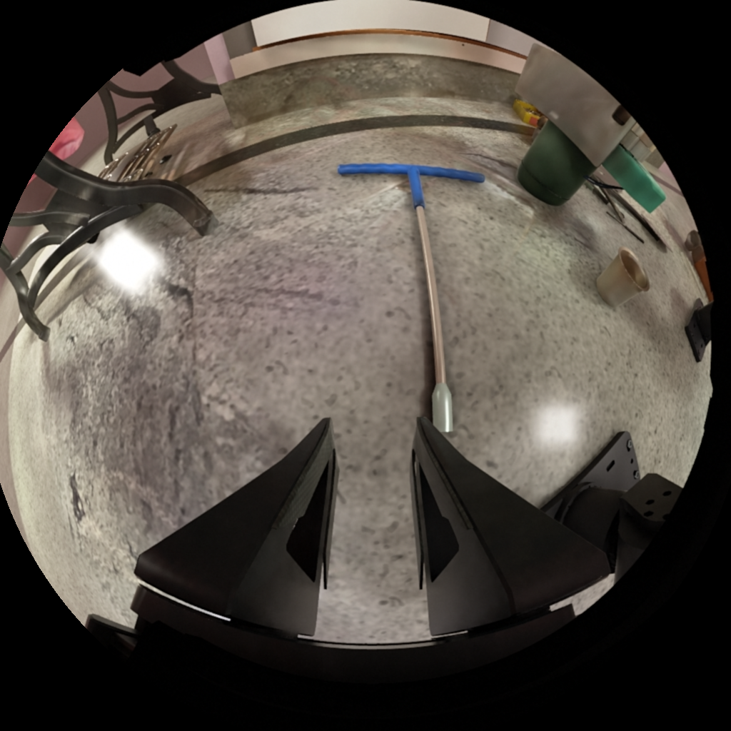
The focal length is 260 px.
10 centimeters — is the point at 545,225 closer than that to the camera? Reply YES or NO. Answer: NO.
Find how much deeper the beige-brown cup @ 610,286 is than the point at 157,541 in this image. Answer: 3.6 centimeters.
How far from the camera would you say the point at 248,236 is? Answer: 23.3 centimeters.
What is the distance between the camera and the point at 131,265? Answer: 23.7 centimeters.
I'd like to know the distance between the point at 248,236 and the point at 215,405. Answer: 17.1 centimeters.
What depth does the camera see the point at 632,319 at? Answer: 20.4 centimeters.
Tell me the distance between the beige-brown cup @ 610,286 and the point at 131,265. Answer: 58.3 centimeters.
